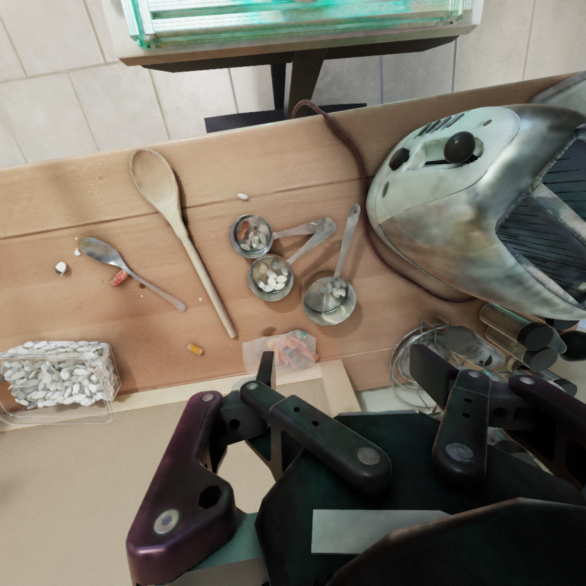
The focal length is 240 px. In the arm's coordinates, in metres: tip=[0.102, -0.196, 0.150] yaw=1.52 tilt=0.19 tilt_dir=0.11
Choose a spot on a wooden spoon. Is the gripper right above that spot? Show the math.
Wooden spoon: pixel (143, 162)
Spot straight below the gripper: (302, 261)
Error right in the picture ≈ -0.207 m
Error up in the picture ≈ 0.147 m
Picture right, in the arm's axes = (cos(yaw), sin(yaw)) = (cos(1.52), sin(1.52)) = (0.051, 0.999)
Picture up, in the arm's axes = (-sin(yaw), cos(yaw)) = (-0.999, 0.051)
Move = error right × picture right + error up × picture up = -0.207 × (0.051, 0.999) + 0.147 × (-0.999, 0.051) = (-0.157, -0.199) m
Goal = tip + move = (0.102, -0.196) + (-0.157, -0.199) = (-0.055, -0.395) m
Length of the move = √((-0.157)² + (-0.199)²) = 0.253 m
Lined up (within 0.02 m)? 0.253 ≥ 0.02, so no
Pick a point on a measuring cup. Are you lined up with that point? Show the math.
Measuring cup: pixel (265, 266)
Spot straight below the gripper: (302, 261)
Error right in the picture ≈ -0.060 m
Error up in the picture ≈ -0.004 m
Picture right, in the arm's axes = (cos(yaw), sin(yaw)) = (cos(1.52), sin(1.52)) = (0.051, 0.999)
Picture up, in the arm's axes = (-sin(yaw), cos(yaw)) = (-0.999, 0.051)
Move = error right × picture right + error up × picture up = -0.060 × (0.051, 0.999) + (-0.004) × (-0.999, 0.051) = (0.001, -0.060) m
Goal = tip + move = (0.102, -0.196) + (0.001, -0.060) = (0.103, -0.256) m
Length of the move = √(0.001² + (-0.060)²) = 0.060 m
Lined up (within 0.02 m)? 0.060 ≥ 0.02, so no
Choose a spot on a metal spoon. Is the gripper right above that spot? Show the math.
Metal spoon: pixel (112, 254)
Spot straight below the gripper: (302, 261)
Error right in the picture ≈ -0.289 m
Error up in the picture ≈ 0.026 m
Picture right, in the arm's axes = (cos(yaw), sin(yaw)) = (cos(1.52), sin(1.52)) = (0.051, 0.999)
Picture up, in the arm's axes = (-sin(yaw), cos(yaw)) = (-0.999, 0.051)
Move = error right × picture right + error up × picture up = -0.289 × (0.051, 0.999) + 0.026 × (-0.999, 0.051) = (-0.041, -0.287) m
Goal = tip + move = (0.102, -0.196) + (-0.041, -0.287) = (0.061, -0.483) m
Length of the move = √((-0.041)² + (-0.287)²) = 0.290 m
Lined up (within 0.02 m)? 0.290 ≥ 0.02, so no
